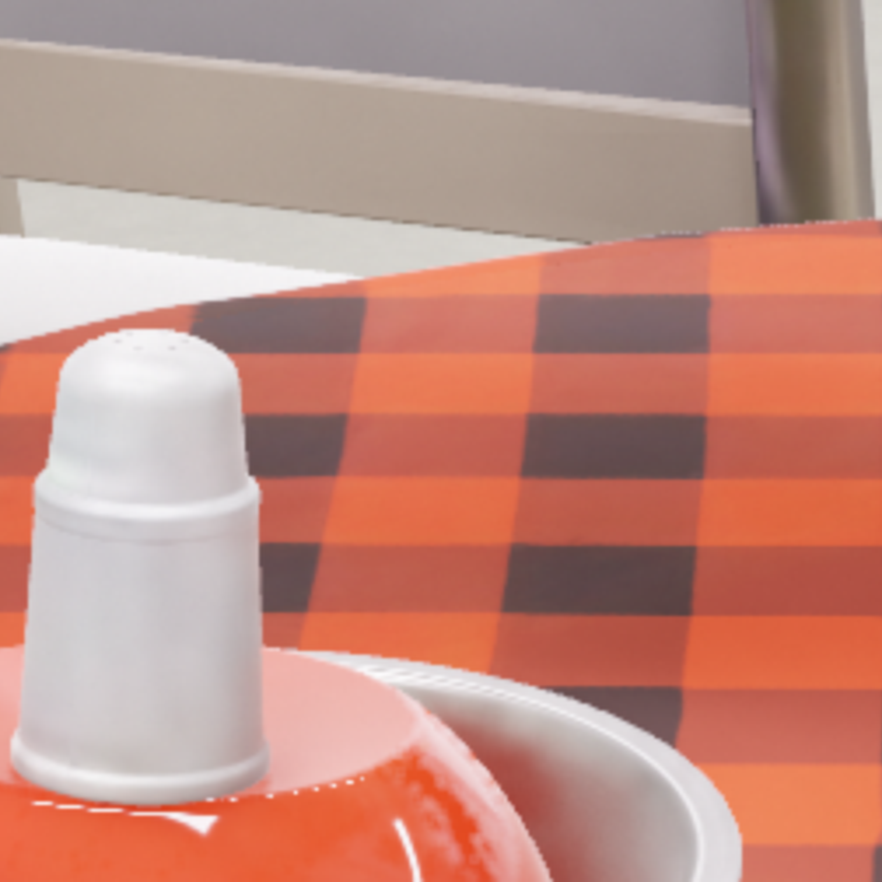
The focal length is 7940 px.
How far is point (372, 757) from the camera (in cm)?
131.3
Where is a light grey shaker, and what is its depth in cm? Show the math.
Location: (152, 460)
Endpoints: (140, 329), (140, 804)
Apparent size = 804 - 329 = 475 px
Actual size: about 7.7 cm
Distance = focal length * actual size / apparent size = 7940 * 7.7 / 475 = 128.7 cm
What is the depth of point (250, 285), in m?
2.70
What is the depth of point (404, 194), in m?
2.66
